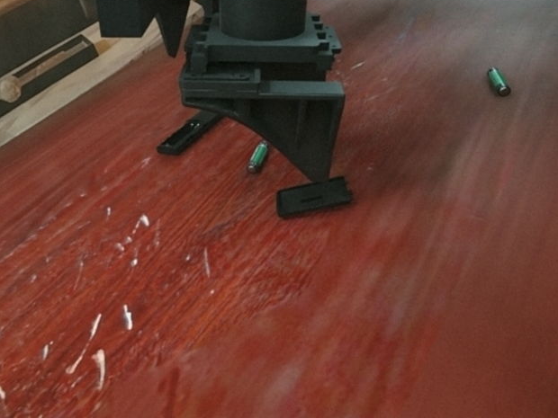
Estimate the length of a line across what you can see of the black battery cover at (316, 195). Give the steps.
True size: about 5.7 cm
Edge pixels: (276, 204), (347, 189)
Apparent size = sqrt((347 - 276)^2 + (204 - 189)^2) = 73 px
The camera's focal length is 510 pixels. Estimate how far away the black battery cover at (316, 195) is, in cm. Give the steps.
Depth = focal length * true size / apparent size = 510 * 5.7 / 73 = 39.8 cm
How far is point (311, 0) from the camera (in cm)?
92.9
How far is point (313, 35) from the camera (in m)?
0.330
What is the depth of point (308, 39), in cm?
32.4
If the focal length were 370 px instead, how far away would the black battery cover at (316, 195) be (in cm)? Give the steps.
Depth = focal length * true size / apparent size = 370 * 5.7 / 73 = 28.9 cm
